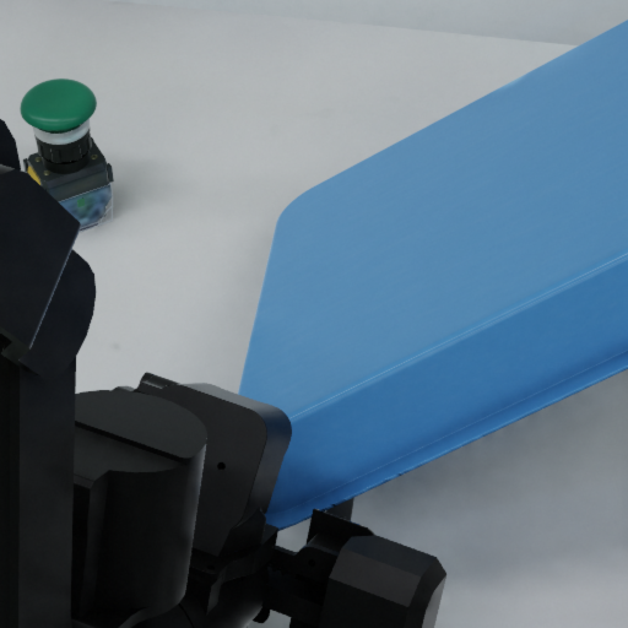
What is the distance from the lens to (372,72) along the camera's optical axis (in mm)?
1194

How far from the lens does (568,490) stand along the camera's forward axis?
963mm

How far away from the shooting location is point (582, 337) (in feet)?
2.66

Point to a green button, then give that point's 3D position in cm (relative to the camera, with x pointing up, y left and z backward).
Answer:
(66, 103), at (10.8, 12.7, -105.3)

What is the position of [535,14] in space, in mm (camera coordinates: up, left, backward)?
(176, -130, -1206)

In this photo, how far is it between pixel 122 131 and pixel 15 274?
66.3 cm

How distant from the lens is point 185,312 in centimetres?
105.7

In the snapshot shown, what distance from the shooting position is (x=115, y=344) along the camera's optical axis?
1.04m

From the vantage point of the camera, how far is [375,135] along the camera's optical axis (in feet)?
3.78

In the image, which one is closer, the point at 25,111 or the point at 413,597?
the point at 413,597

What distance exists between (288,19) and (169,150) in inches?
5.38

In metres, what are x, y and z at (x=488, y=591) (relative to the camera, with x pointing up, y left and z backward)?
(-0.125, -0.078, -0.922)

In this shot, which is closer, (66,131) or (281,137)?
(66,131)

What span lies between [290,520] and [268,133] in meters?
0.36

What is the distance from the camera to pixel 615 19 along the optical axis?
47.15 inches

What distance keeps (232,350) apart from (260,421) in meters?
0.27

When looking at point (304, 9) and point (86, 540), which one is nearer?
point (86, 540)

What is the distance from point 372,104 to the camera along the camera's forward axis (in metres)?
1.17
